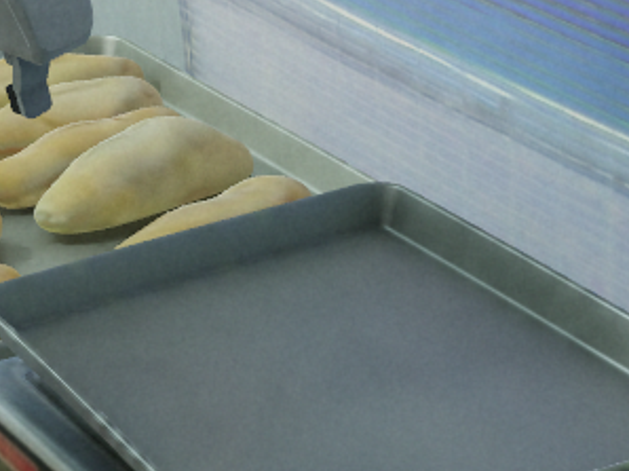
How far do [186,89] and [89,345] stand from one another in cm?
62.6

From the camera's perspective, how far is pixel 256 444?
45.24 inches

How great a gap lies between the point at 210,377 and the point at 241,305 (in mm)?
80

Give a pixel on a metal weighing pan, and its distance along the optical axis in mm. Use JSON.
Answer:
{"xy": [486, 372], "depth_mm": 1198}

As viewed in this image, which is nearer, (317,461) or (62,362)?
(317,461)

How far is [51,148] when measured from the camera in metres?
1.718

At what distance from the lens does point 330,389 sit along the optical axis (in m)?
1.193

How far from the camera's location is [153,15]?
81.60 inches

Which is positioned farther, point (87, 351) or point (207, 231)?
point (207, 231)

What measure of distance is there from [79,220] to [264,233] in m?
0.335

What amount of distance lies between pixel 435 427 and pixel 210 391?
111 millimetres

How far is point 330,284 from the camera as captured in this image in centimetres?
130.3

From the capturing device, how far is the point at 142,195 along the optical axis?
1663 millimetres

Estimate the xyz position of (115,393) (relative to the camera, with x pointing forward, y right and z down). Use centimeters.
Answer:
(120.2, -9.0, 7.1)

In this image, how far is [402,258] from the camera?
4.350ft

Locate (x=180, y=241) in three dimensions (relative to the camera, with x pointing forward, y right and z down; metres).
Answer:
(1.318, -0.066, 0.003)

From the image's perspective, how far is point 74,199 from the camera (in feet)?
5.426

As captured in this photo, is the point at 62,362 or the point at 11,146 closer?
the point at 62,362
